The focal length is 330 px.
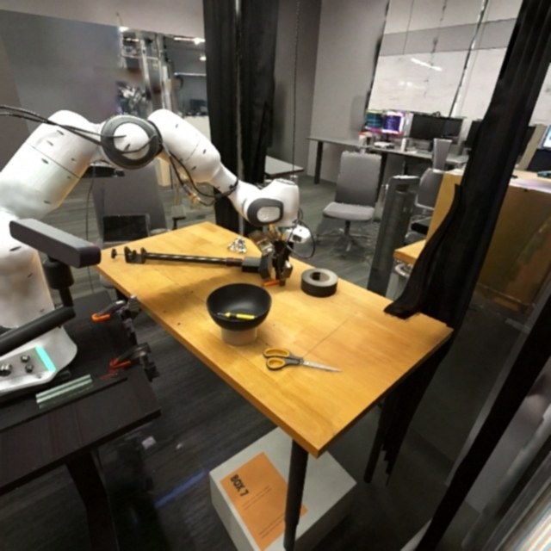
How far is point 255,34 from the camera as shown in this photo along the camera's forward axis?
1.341m

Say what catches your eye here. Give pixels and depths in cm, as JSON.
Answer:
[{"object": "scissors", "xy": [291, 359], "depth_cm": 82.5}, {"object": "black bowl", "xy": [225, 297], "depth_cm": 91.8}, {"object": "dark grey tape roll", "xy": [311, 284], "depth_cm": 107.6}]

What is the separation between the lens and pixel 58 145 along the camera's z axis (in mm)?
647

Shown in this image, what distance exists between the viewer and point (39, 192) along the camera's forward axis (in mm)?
650

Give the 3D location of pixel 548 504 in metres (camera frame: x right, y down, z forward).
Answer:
(0.291, 0.245, 0.349)

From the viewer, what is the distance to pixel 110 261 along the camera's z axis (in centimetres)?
125.7

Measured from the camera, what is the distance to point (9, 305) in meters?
0.692

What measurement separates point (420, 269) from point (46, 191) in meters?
0.984

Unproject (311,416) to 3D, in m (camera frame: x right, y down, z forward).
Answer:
(0.075, 0.295, 0.687)

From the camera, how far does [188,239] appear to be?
146.6 centimetres

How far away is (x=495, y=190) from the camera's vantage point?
807 mm

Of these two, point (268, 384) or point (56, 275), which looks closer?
point (56, 275)

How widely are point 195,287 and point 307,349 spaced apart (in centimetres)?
46.7

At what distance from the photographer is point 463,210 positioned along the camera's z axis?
92.6 cm

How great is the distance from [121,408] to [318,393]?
46.1cm

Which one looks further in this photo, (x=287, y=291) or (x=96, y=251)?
(x=287, y=291)

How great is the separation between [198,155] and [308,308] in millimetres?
546
